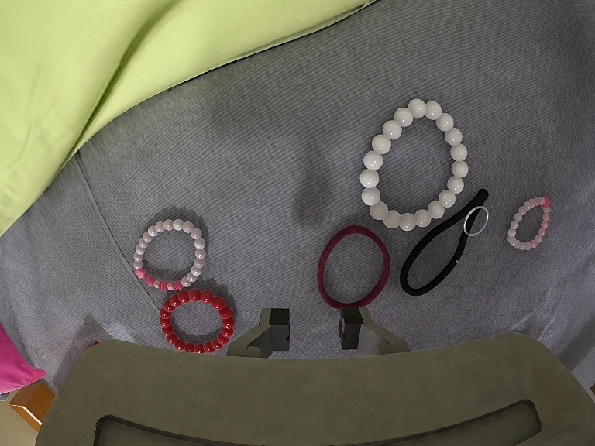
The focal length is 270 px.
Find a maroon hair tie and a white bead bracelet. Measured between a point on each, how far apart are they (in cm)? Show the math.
Maroon hair tie: pixel (350, 228), depth ~ 16.0 cm
White bead bracelet: pixel (455, 187), depth ~ 14.6 cm
Difference across the image ~ 6.9 cm
Depth difference = 16.0 - 14.6 = 1.4 cm
Distance = sqrt(difference across the image**2 + depth difference**2) = sqrt(6.9**2 + 1.4**2) = 7.0 cm
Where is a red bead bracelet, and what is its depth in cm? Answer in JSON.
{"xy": [227, 313], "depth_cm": 17.9}
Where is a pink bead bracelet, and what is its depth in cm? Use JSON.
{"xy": [545, 201], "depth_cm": 15.0}
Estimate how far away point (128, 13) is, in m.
0.095
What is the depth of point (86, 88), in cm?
11.1
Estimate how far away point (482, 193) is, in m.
0.150
